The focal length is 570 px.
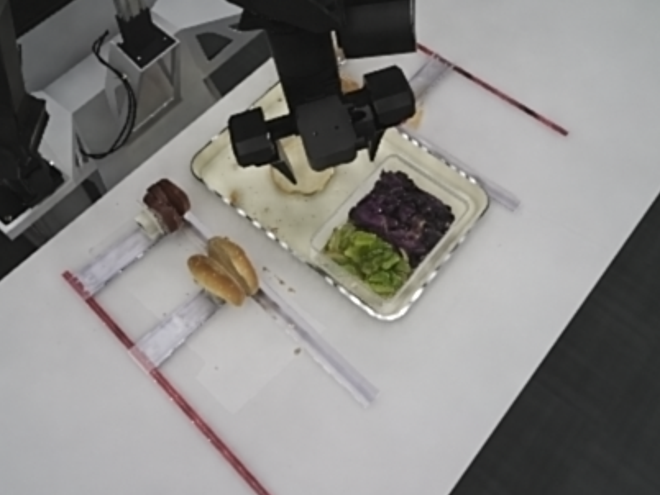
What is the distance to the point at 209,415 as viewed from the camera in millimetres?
680

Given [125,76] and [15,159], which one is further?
[125,76]

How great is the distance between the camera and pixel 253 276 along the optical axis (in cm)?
68.8

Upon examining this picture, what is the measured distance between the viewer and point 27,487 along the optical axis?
24.72 inches

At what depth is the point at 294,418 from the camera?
0.687 m

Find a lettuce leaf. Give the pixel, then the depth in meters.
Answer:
(373, 256), 0.745 meters

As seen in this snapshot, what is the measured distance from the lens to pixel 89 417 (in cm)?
66.7

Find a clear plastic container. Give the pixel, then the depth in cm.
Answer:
[458, 197], 78.1 cm

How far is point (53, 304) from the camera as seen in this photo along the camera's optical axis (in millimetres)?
724

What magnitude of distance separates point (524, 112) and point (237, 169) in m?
0.459

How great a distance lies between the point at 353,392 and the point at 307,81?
14.99 inches

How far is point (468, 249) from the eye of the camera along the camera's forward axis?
2.647ft

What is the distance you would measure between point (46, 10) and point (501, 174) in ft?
2.451

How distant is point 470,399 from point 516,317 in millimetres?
129

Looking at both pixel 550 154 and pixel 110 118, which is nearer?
pixel 550 154

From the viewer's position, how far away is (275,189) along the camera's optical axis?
0.824 metres

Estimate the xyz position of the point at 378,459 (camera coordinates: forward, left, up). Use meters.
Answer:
(0.675, -0.055, -0.247)

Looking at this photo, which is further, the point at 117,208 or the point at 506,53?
the point at 506,53

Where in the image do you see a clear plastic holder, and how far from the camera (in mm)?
[150,349], 704 mm

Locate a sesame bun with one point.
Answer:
(204, 264)

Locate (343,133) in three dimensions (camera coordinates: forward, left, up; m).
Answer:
(0.520, -0.012, 0.103)
